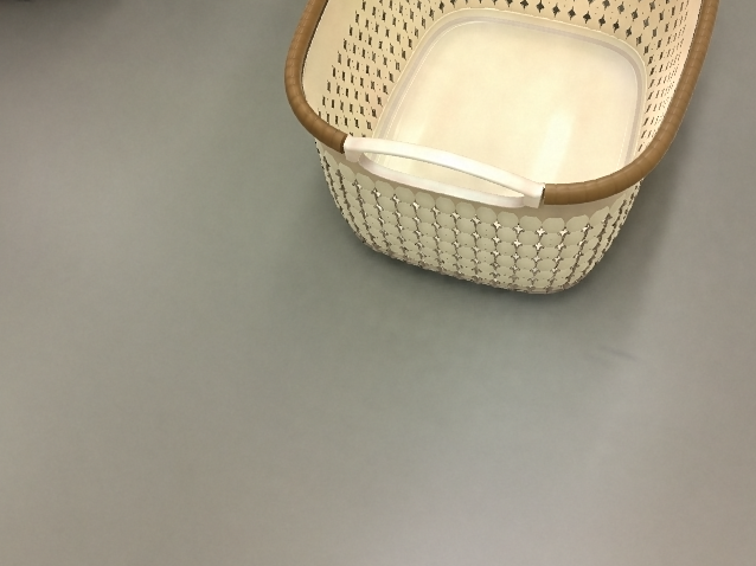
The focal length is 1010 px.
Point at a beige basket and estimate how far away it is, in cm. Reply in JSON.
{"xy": [484, 167], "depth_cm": 53.5}
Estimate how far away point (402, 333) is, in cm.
68.0
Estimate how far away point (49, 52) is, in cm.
83.1
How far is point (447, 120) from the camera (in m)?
0.757
